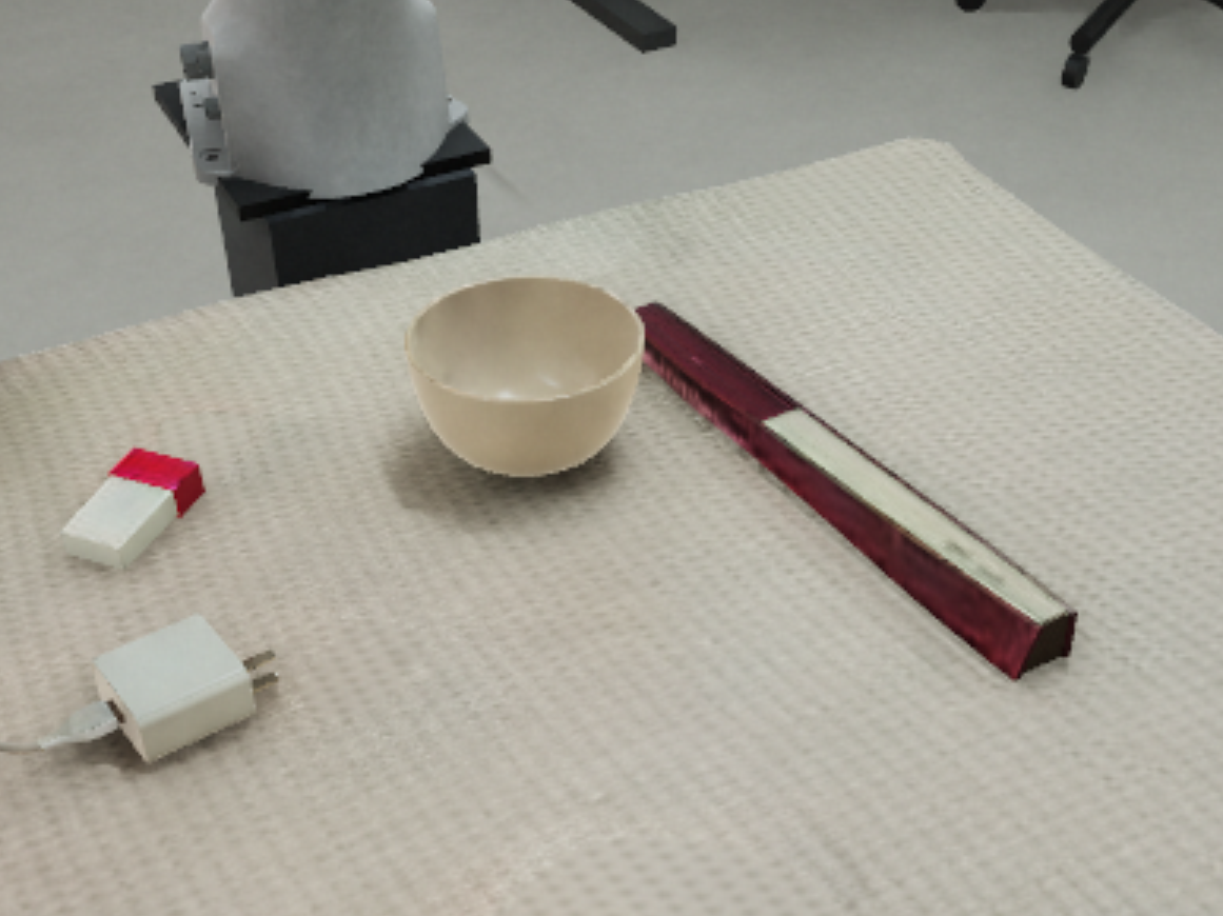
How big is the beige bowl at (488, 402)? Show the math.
True size ≈ 10.7 cm
Opposite edges: (411, 375), (638, 375)
Apparent size = 638 - 411 = 227 px
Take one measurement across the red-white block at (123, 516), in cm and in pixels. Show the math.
True size ≈ 4.9 cm
Opposite edges: (85, 558), (152, 486)
Apparent size = sqrt((152 - 85)^2 + (558 - 486)^2) = 98 px
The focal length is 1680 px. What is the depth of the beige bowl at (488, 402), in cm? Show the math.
Distance = focal length * true size / apparent size = 1680 * 10.7 / 227 = 79.2 cm
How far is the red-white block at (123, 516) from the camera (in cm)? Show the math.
Distance = focal length * true size / apparent size = 1680 * 4.9 / 98 = 84.0 cm
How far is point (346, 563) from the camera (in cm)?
79.0
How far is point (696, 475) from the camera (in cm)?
83.2
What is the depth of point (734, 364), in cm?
87.3
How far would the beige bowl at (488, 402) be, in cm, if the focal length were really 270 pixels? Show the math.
Distance = focal length * true size / apparent size = 270 * 10.7 / 227 = 12.7 cm
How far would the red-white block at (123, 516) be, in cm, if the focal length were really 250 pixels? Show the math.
Distance = focal length * true size / apparent size = 250 * 4.9 / 98 = 12.5 cm
